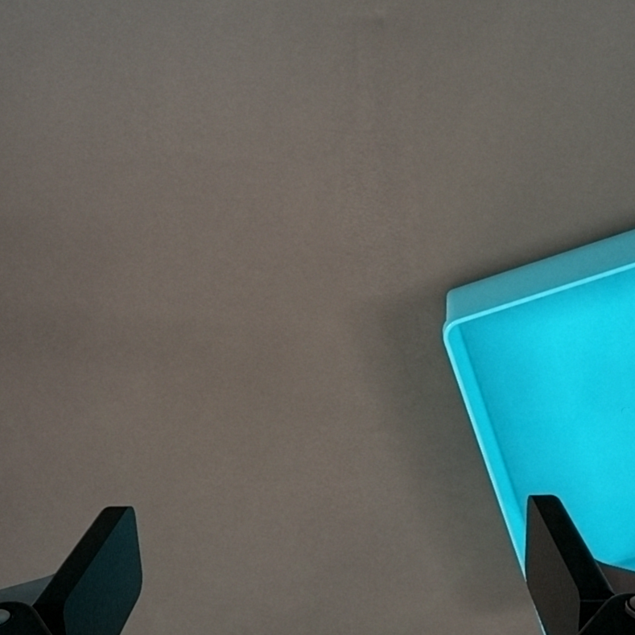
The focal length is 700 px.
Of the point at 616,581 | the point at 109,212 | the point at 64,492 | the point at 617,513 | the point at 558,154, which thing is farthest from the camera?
the point at 64,492

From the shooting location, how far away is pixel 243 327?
0.603 metres

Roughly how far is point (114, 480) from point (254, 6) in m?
0.433

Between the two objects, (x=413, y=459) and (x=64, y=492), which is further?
(x=64, y=492)

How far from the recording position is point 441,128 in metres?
0.535

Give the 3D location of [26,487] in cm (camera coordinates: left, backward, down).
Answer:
(27.9, -67.7, 16.3)

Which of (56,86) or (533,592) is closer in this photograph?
(533,592)

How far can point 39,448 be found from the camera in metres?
0.662

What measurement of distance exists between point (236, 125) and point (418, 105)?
140 mm

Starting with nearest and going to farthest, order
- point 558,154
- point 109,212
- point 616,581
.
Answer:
point 616,581, point 558,154, point 109,212

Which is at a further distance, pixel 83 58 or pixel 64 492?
pixel 64 492

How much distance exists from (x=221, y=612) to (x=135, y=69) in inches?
20.24

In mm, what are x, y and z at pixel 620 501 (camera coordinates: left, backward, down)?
(-274, -616, 167)

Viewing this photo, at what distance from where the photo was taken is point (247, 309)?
0.597 meters

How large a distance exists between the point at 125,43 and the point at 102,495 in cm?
40.3

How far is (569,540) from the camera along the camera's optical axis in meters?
0.127

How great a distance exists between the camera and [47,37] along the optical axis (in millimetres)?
544

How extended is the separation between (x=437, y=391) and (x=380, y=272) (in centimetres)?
11.8

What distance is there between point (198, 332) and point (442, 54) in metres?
0.298

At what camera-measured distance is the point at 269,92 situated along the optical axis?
0.540 meters

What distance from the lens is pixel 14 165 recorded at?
1.896 ft

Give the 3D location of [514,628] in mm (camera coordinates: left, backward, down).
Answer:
(-195, -675, 308)

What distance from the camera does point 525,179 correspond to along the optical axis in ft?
1.772
